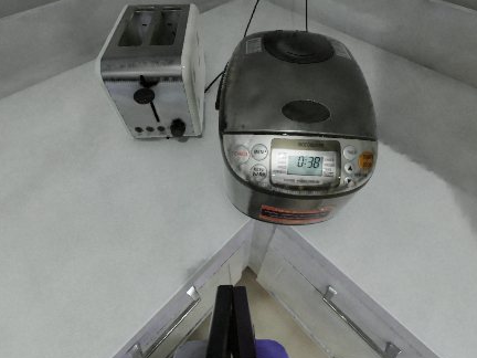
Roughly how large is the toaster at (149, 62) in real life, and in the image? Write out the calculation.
Physical span ≈ 26.9 cm
Opposite edges: (149, 4), (151, 136)
Span in pixels = √((151 − 149)² + (136 − 4)²) = 132 px
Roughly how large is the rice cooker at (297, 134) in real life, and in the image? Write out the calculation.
Physical span ≈ 30.6 cm
Opposite edges: (287, 30), (307, 225)
Span in pixels = √((307 − 287)² + (225 − 30)²) = 196 px
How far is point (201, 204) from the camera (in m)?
0.441
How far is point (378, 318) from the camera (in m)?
0.428
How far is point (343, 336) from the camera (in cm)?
66.1
